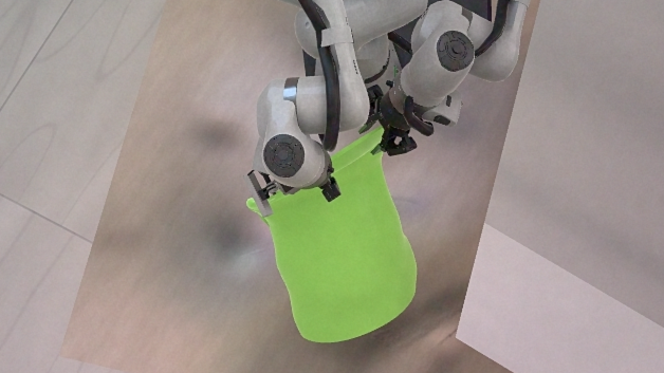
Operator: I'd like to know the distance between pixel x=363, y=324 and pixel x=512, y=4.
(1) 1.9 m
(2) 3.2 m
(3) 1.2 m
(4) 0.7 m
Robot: 4
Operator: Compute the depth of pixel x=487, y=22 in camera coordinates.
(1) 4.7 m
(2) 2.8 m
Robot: 2
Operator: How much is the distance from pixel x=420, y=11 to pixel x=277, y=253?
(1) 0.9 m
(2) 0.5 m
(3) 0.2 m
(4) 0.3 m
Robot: 2
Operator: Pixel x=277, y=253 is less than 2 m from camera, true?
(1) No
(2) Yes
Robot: 1
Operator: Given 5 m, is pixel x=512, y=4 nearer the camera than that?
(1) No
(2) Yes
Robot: 2
